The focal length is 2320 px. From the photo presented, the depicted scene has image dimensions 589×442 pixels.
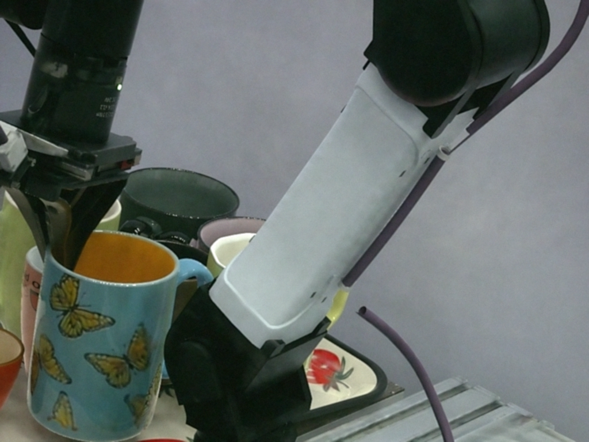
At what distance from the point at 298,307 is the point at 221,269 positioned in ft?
0.599

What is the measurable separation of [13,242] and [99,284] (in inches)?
7.13

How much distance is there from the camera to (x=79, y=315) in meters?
1.456

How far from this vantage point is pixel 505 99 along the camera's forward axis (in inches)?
50.80

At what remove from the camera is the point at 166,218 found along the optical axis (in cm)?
168.0

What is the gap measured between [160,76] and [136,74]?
0.087 ft

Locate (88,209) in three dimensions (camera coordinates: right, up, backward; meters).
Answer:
(-0.131, 0.007, -1.479)

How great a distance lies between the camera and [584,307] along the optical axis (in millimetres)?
1652

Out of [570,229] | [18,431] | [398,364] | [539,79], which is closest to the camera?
[539,79]

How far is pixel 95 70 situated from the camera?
1.414 m

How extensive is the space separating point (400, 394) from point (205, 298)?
1.095 ft

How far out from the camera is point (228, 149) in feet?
5.995

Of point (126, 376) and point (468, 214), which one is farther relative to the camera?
point (468, 214)

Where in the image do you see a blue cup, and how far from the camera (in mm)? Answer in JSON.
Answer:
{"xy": [115, 380], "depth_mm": 1474}

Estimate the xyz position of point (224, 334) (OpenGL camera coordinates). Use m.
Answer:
(-0.042, -0.068, -1.393)

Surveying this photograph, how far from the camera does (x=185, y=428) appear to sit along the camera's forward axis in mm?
1567

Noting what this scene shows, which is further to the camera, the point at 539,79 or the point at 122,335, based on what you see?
the point at 122,335

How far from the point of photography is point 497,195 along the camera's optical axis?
1.679 m
